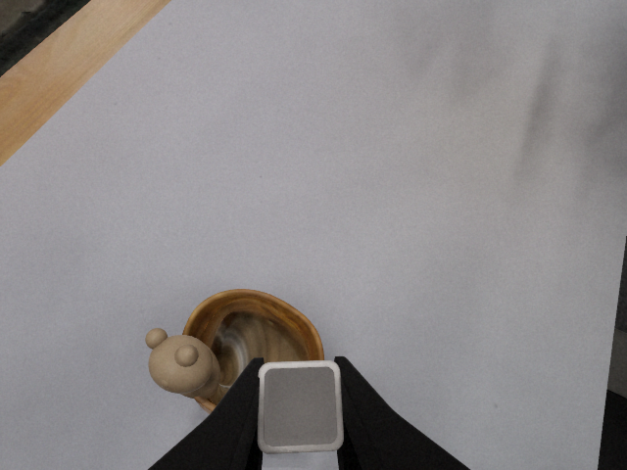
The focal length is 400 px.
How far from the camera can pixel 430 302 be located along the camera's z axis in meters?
0.304

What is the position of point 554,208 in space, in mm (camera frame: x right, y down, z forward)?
(210, -23, 349)

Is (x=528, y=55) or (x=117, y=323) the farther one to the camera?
(x=528, y=55)

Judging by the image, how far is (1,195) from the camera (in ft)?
1.051

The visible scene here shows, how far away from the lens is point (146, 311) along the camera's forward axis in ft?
0.943

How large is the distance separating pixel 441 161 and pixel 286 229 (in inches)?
6.16

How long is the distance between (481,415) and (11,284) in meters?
0.343

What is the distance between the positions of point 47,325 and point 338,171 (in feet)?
0.816

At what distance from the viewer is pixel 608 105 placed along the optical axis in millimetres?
409

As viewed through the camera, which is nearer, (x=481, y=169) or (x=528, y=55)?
(x=481, y=169)

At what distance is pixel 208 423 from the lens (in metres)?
0.073

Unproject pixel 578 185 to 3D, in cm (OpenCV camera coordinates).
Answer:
(23.9, -4.5, 36.2)

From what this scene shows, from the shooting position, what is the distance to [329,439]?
3.84 inches

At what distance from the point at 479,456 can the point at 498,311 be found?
10.2cm

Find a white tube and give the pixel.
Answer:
(309, 405)

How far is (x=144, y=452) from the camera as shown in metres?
0.249

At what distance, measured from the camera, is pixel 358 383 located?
91 mm

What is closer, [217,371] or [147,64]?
[217,371]
